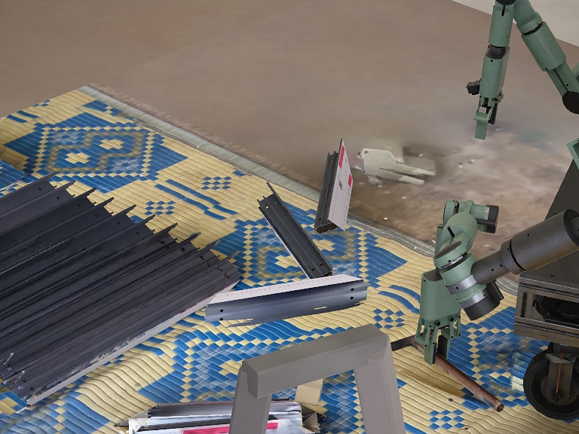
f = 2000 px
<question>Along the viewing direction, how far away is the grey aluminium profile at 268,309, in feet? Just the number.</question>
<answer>14.0</answer>
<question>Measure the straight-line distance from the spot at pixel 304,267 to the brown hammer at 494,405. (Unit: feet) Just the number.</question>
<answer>2.1</answer>
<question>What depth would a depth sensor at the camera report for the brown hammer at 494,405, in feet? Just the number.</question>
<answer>13.0</answer>
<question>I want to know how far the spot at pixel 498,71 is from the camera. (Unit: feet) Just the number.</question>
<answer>14.3</answer>
